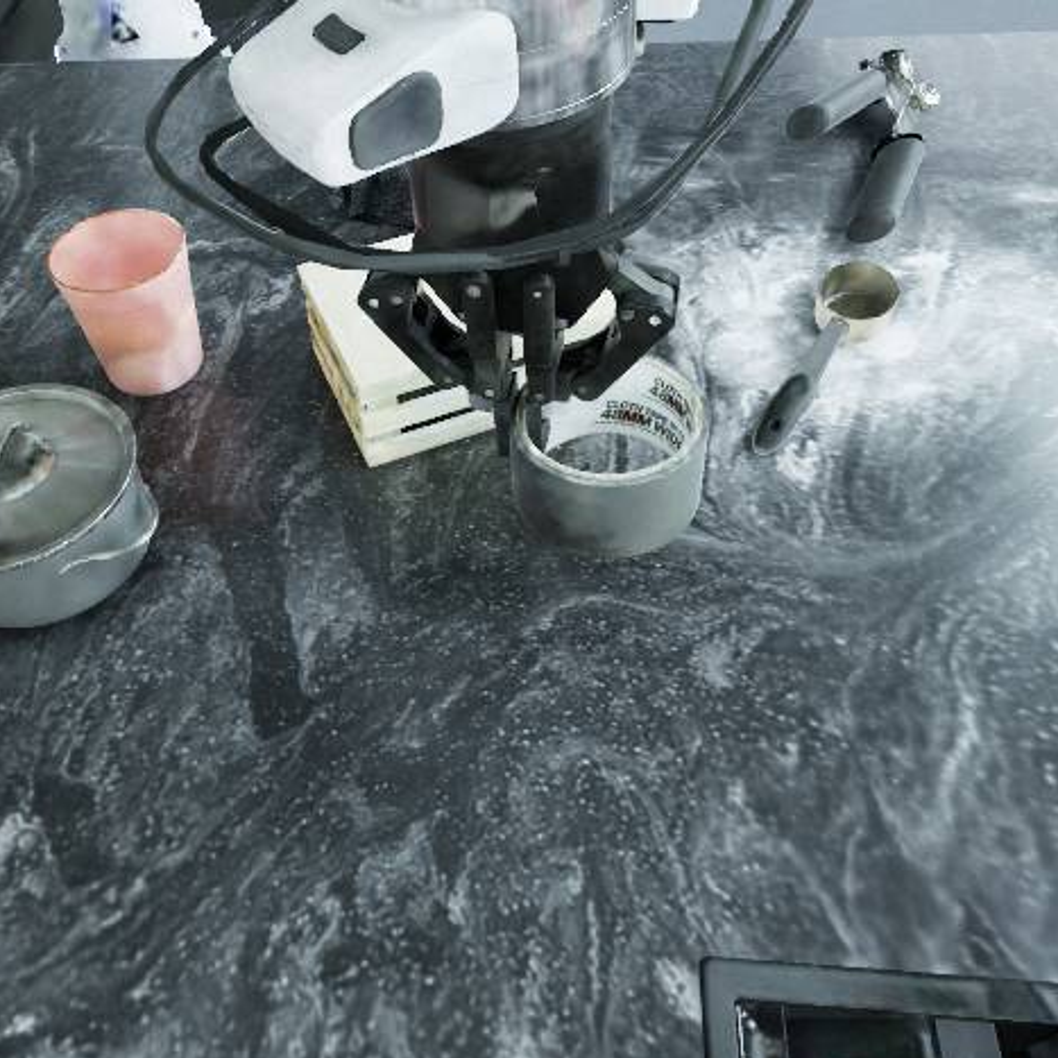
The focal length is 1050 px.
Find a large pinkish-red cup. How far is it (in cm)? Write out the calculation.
Location: (121, 322)
Endpoints: (110, 213), (137, 394)
Apparent size = sqrt((137 - 110)**2 + (394 - 213)**2) = 183 px
Real size ~ 10.2 cm
Distance from the camera = focal length * real size / apparent size = 1050 * 10.2 / 183 = 58.5 cm
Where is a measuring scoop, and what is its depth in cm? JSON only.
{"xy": [866, 291], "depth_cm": 60.3}
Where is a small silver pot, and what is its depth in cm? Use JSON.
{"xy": [114, 540], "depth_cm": 50.0}
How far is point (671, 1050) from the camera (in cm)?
37.1
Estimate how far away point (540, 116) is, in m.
0.325
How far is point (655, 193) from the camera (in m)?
0.321
